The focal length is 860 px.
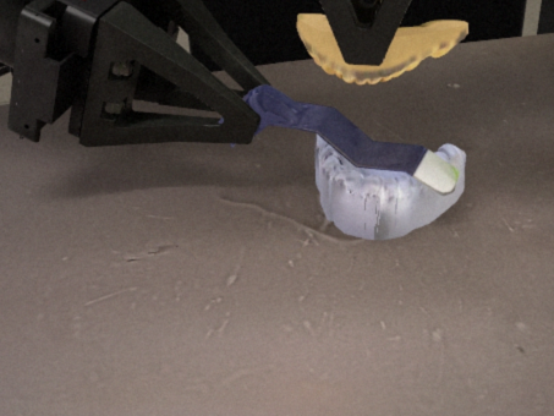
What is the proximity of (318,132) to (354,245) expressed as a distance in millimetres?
53

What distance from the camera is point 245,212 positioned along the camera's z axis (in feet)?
1.34

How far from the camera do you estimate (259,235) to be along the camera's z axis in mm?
393

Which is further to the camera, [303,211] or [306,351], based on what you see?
[303,211]

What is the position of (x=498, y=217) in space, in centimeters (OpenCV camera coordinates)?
(10.3, 0.4, 39.7)

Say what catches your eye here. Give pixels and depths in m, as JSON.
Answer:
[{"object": "dark blue strip", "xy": [332, 132], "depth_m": 0.387}]

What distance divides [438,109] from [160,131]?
0.549 ft

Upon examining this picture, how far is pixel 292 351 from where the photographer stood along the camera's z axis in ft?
1.09

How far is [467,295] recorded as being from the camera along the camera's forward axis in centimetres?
35.4

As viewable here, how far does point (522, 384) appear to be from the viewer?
0.31 meters

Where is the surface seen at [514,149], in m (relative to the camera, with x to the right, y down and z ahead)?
(0.123, -0.030, 0.444)

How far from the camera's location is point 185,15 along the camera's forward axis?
0.40 metres

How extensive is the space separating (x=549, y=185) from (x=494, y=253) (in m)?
0.06

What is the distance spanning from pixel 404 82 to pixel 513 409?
9.96 inches

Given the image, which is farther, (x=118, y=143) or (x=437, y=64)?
(x=437, y=64)

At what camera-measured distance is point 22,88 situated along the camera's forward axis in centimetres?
37.3

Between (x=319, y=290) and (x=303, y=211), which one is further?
(x=303, y=211)

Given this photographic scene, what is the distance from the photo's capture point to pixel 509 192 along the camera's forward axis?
41.3 centimetres
